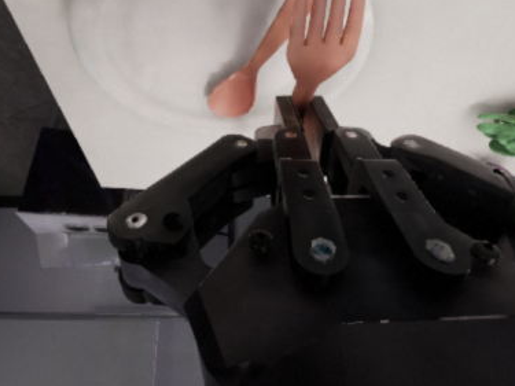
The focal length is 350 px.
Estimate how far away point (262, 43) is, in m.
0.195
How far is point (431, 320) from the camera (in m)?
0.043
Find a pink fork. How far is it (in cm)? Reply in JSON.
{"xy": [322, 54], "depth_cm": 12.9}
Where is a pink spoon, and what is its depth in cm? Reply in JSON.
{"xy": [234, 99], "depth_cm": 26.7}
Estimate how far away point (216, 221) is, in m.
0.119
